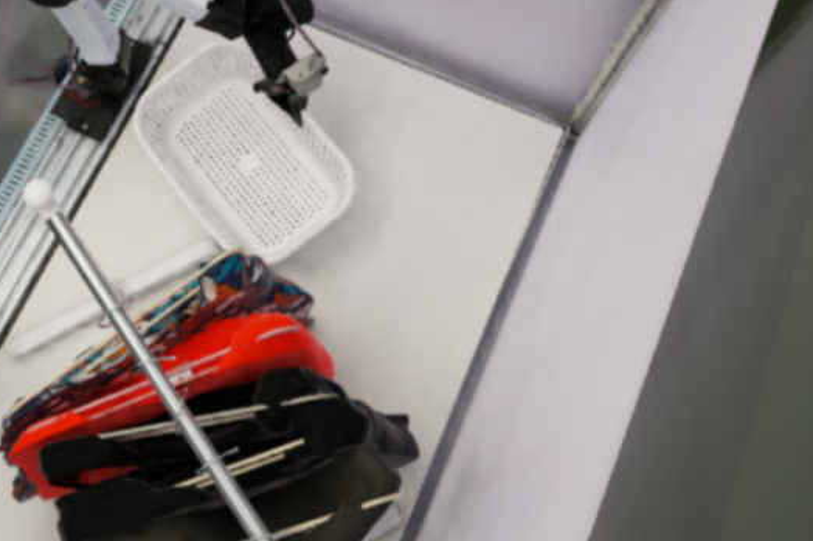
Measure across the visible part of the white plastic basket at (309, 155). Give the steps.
Physical size ≈ 37.1 cm
Edges: (175, 68), (311, 238)
Size in the image = √((311 − 175)² + (238 − 68)²) = 218 px
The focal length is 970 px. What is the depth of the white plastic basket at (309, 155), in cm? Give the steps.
Distance = focal length × physical size ÷ size in the image = 970 × 37.1 ÷ 218 = 165.1 cm
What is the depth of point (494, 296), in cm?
162.3
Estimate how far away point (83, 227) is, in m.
1.643
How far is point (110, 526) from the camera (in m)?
1.053
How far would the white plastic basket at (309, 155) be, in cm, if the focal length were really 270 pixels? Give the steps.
Distance = focal length × physical size ÷ size in the image = 270 × 37.1 ÷ 218 = 45.9 cm
